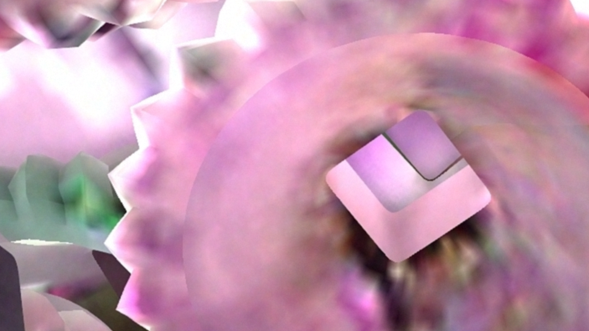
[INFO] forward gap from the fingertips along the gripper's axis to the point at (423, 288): 2.3 centimeters.
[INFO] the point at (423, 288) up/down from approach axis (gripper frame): 1.1 centimeters down.
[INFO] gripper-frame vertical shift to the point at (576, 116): 1.4 centimeters up.
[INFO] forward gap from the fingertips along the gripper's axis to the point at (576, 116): 1.1 centimeters.
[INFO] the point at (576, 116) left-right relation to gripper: Right.
